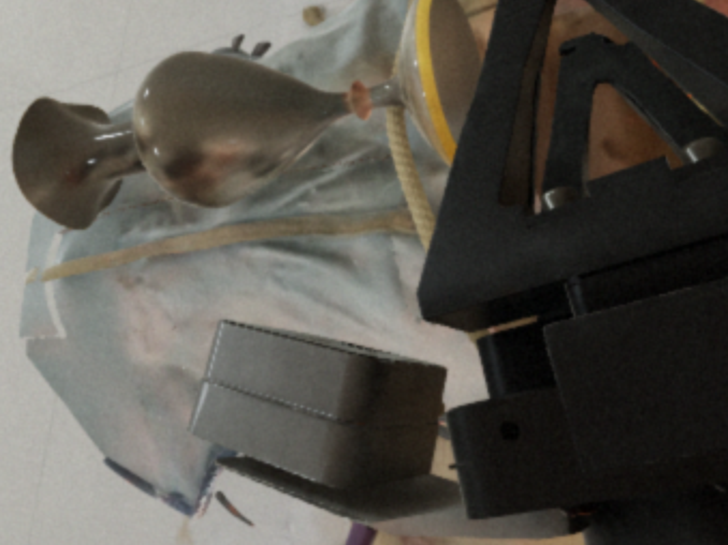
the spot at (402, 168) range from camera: 29 centimeters
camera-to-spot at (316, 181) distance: 33 centimeters
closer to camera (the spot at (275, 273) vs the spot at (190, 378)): the spot at (275, 273)
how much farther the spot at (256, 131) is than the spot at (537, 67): 18 centimeters
